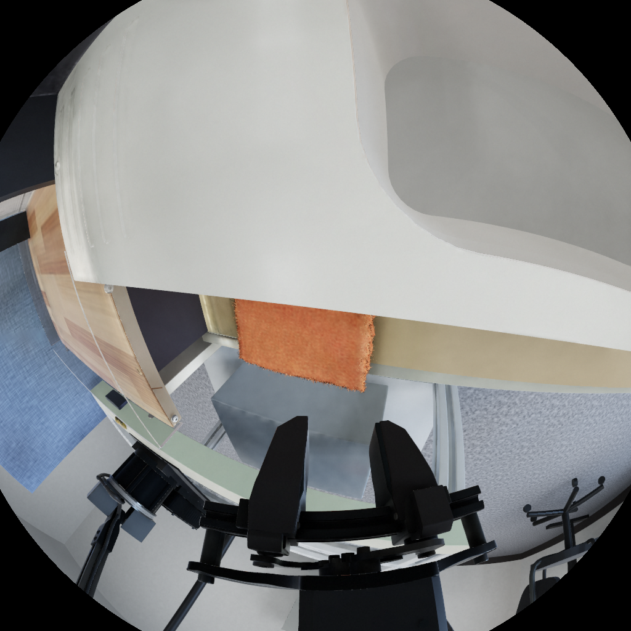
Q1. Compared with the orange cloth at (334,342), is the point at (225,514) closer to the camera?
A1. Yes.

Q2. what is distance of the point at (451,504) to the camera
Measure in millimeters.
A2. 61 mm.

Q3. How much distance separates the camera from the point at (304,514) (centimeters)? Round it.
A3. 6 cm.

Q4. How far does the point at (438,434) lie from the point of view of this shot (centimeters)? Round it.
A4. 32 cm.

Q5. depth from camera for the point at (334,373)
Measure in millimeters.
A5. 168 mm.

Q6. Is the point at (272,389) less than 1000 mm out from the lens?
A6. Yes.

